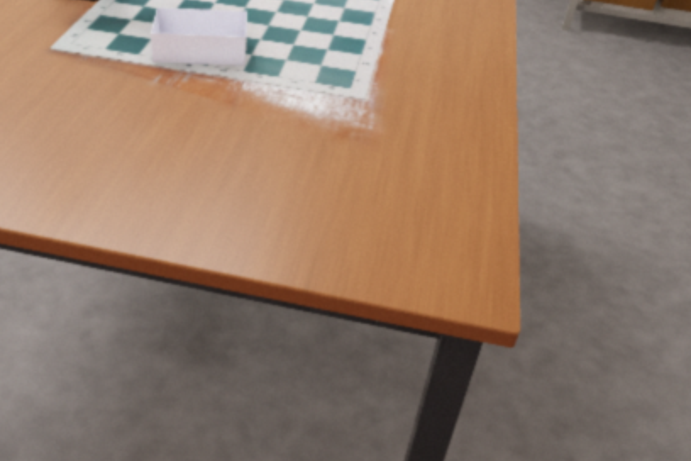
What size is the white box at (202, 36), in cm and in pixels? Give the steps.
Physical size ≈ 14.4 cm
Edge pixels: (151, 34), (245, 38)
Size in the image = √((245 − 151)² + (38 − 34)²) = 94 px
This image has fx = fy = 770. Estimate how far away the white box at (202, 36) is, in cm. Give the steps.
Depth = focal length × physical size ÷ size in the image = 770 × 14.4 ÷ 94 = 118.0 cm
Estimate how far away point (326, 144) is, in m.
1.051
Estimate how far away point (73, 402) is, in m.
1.594
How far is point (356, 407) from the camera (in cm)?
161.7
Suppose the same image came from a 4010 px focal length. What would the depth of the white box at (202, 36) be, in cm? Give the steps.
Depth = focal length × physical size ÷ size in the image = 4010 × 14.4 ÷ 94 = 614.3 cm
